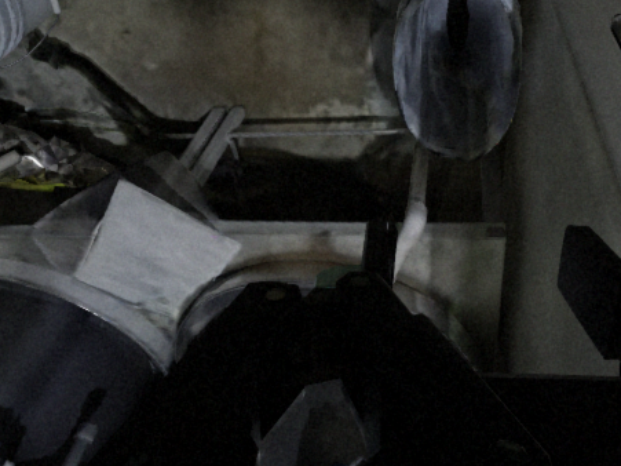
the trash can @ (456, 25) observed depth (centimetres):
98.9
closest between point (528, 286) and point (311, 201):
point (528, 286)
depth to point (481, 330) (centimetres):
94.4
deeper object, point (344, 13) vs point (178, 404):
point (344, 13)
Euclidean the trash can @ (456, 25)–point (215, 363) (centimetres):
102.4
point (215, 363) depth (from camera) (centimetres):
9.9
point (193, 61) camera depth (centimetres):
119.2
